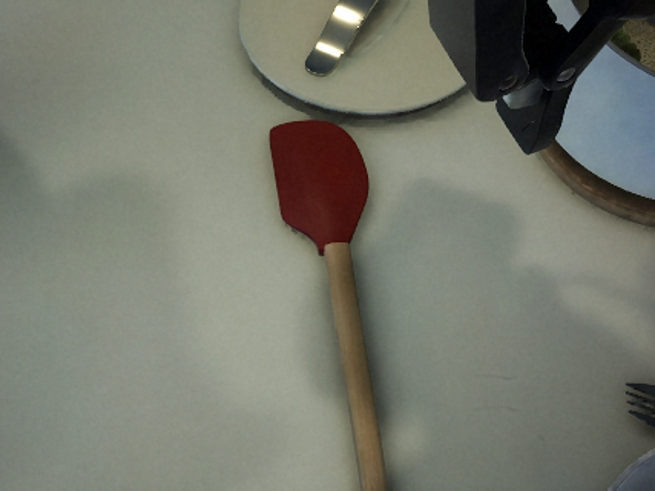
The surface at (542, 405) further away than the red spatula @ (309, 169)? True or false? false
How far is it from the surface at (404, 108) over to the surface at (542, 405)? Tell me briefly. Roughly 22.5cm.
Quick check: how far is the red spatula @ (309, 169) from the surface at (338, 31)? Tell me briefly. I'd say 11.8cm.
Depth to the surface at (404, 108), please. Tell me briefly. 51.6cm or so.
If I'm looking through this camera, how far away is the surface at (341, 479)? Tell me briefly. It's 39.7cm away.
